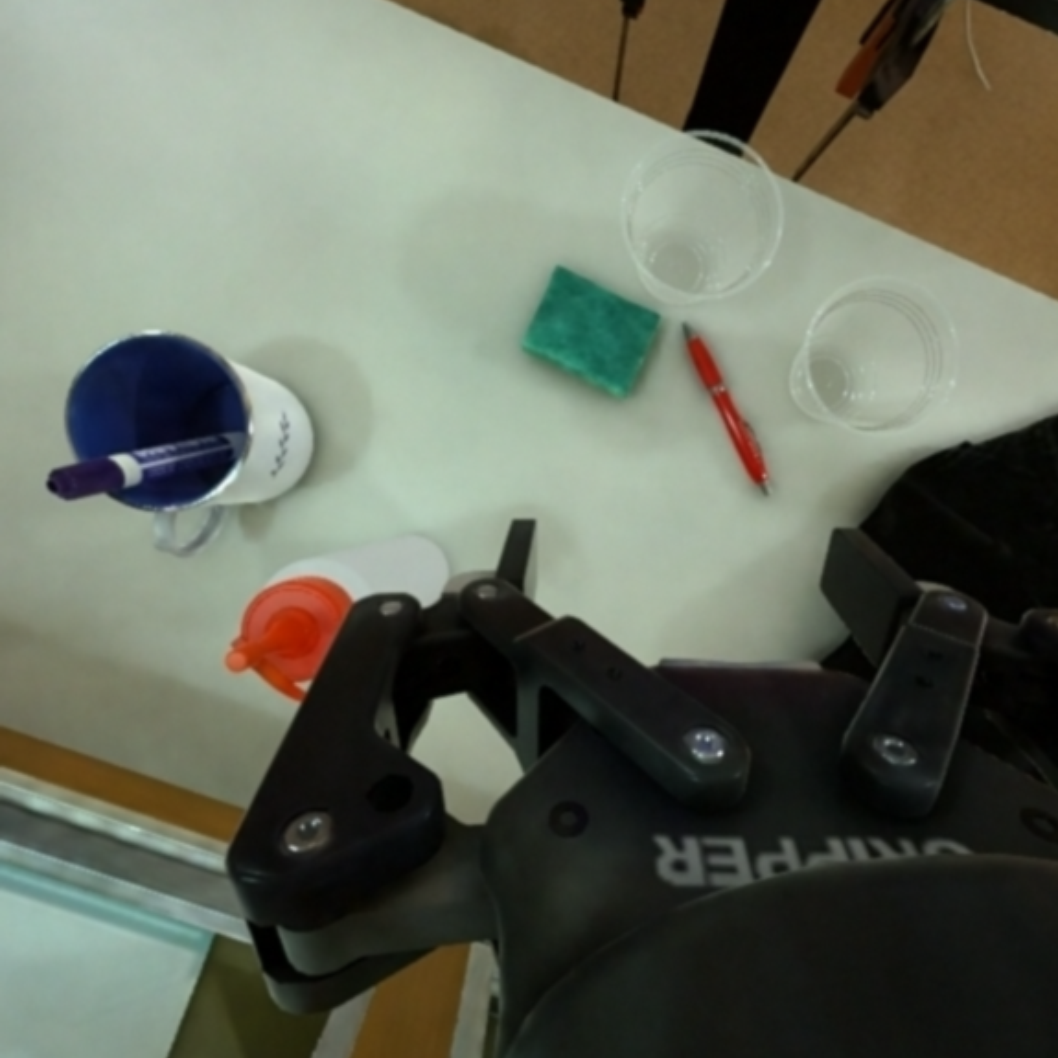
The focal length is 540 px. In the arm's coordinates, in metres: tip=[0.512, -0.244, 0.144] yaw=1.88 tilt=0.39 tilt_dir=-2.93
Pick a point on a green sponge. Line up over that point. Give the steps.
Green sponge: at (600, 333)
Going straight down, the gripper lands at: (611, 512)
Gap right in the image ≈ -0.011 m
Gap up in the image ≈ 0.122 m
Image right, in the arm's axes = (cos(yaw), sin(yaw)) = (cos(1.88), sin(1.88)) = (-0.304, 0.953)
Image up, in the arm's axes = (-sin(yaw), cos(yaw)) = (-0.953, -0.304)
Move = gap right · image right + gap up · image up = -0.011 · (-0.304, 0.953) + 0.122 · (-0.953, -0.304) = (-0.113, -0.048) m
New position = tip + move = (0.512, -0.244) + (-0.113, -0.048) = (0.399, -0.292) m
Distance to move = √((-0.113)² + (-0.048)²) = 0.123 m
Already lined up (within 0.02 m)? 0.123 ≥ 0.02, so no
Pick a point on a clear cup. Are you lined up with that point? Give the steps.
Clear cup: at (893, 363)
Going straight down, the gripper lands at: (611, 512)
Gap right in the image ≈ 0.187 m
Gap up in the image ≈ 0.107 m
Image right, in the arm's axes = (cos(yaw), sin(yaw)) = (cos(1.88), sin(1.88)) = (-0.304, 0.953)
Image up, in the arm's axes = (-sin(yaw), cos(yaw)) = (-0.953, -0.304)
Move = gap right · image right + gap up · image up = 0.187 · (-0.304, 0.953) + 0.107 · (-0.953, -0.304) = (-0.159, 0.146) m
New position = tip + move = (0.512, -0.244) + (-0.159, 0.146) = (0.353, -0.098) m
Distance to move = √((-0.159)² + 0.146²) = 0.216 m
Lined up (within 0.02 m)? 0.216 ≥ 0.02, so no
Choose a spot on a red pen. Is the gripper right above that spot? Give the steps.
Red pen: at (757, 462)
Going straight down, the gripper lands at: (611, 512)
Gap right in the image ≈ 0.103 m
Gap up in the image ≈ 0.039 m
Image right, in the arm's axes = (cos(yaw), sin(yaw)) = (cos(1.88), sin(1.88)) = (-0.304, 0.953)
Image up, in the arm's axes = (-sin(yaw), cos(yaw)) = (-0.953, -0.304)
Move = gap right · image right + gap up · image up = 0.103 · (-0.304, 0.953) + 0.039 · (-0.953, -0.304) = (-0.068, 0.086) m
New position = tip + move = (0.512, -0.244) + (-0.068, 0.086) = (0.444, -0.158) m
Distance to move = √((-0.068)² + 0.086²) = 0.110 m
Lined up (within 0.02 m)? 0.110 ≥ 0.02, so no
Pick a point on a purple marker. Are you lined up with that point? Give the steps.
Purple marker: at (207, 448)
Going straight down, the gripper lands at: (611, 512)
Gap right in the image ≈ -0.255 m
Gap up in the image ≈ 0.036 m
Image right, in the arm's axes = (cos(yaw), sin(yaw)) = (cos(1.88), sin(1.88)) = (-0.304, 0.953)
Image up, in the arm's axes = (-sin(yaw), cos(yaw)) = (-0.953, -0.304)
Move = gap right · image right + gap up · image up = -0.255 · (-0.304, 0.953) + 0.036 · (-0.953, -0.304) = (0.043, -0.254) m
New position = tip + move = (0.512, -0.244) + (0.043, -0.254) = (0.555, -0.498) m
Distance to move = √(0.043² + (-0.254)²) = 0.258 m
Lined up (within 0.02 m)? 0.258 ≥ 0.02, so no
